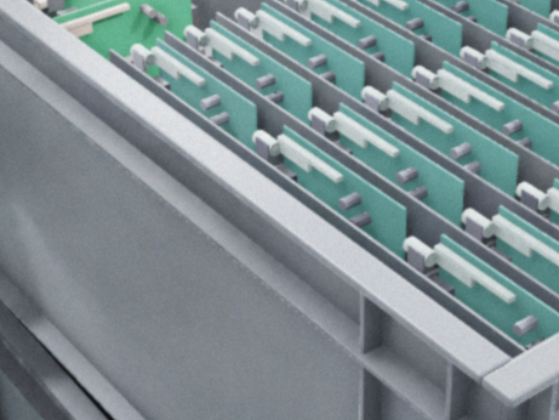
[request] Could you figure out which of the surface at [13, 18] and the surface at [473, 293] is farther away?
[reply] surface at [13, 18]
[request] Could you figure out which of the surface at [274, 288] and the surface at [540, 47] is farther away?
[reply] surface at [540, 47]
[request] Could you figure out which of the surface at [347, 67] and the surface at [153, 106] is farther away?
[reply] surface at [347, 67]
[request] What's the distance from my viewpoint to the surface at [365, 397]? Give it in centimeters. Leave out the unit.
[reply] 61.1
